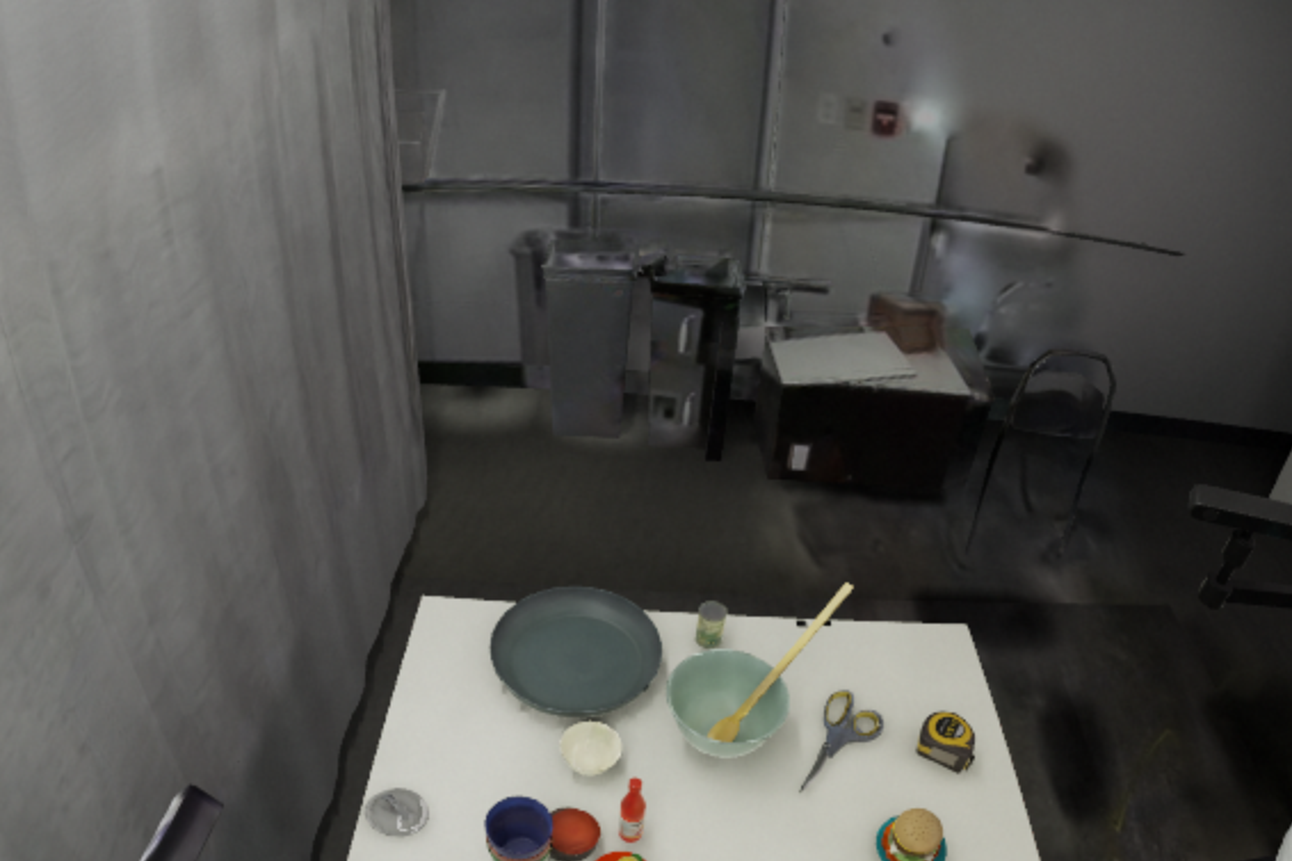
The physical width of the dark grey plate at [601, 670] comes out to 0.26 metres.
